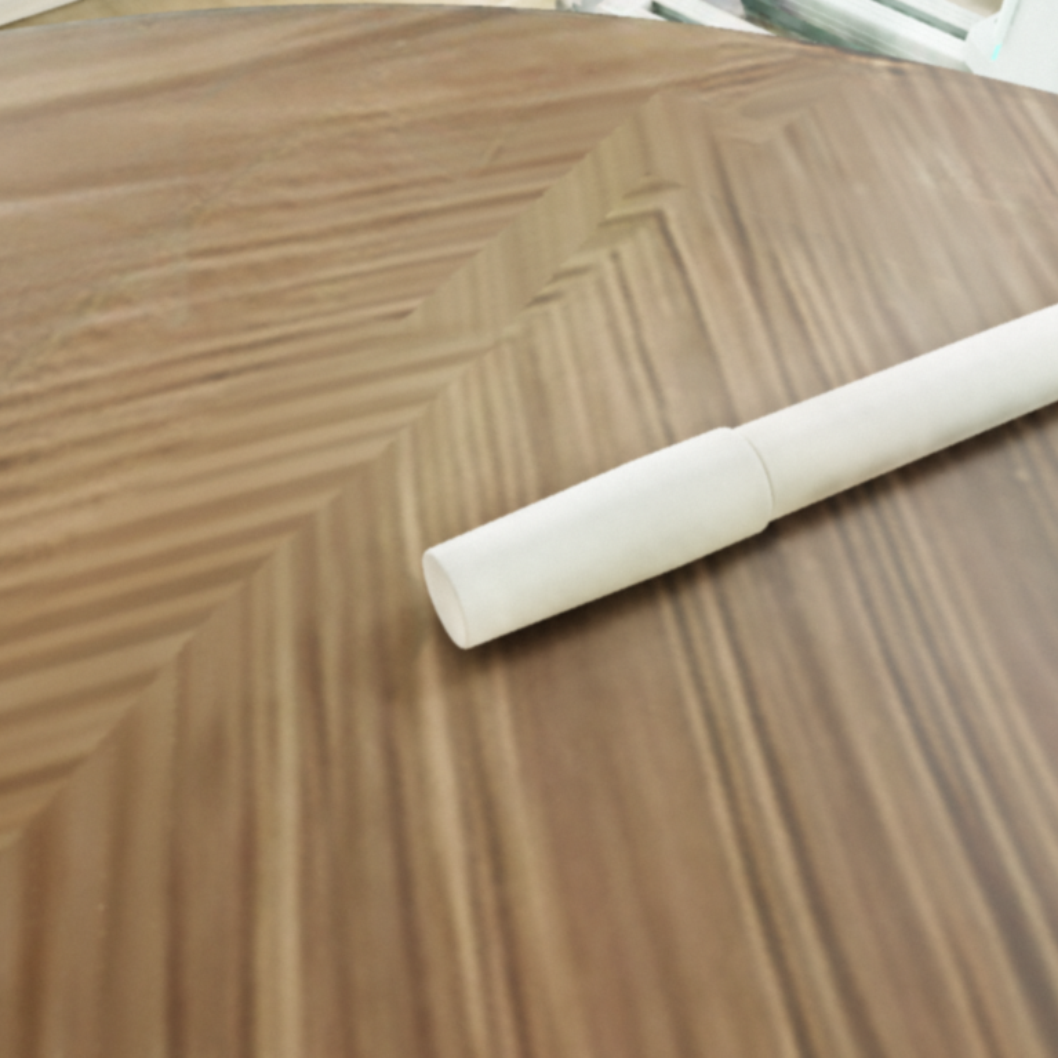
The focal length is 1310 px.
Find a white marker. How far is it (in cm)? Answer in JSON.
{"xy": [821, 439], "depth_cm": 18.1}
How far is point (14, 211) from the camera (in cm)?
21.7
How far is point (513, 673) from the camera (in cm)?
16.9
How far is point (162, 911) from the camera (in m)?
0.15
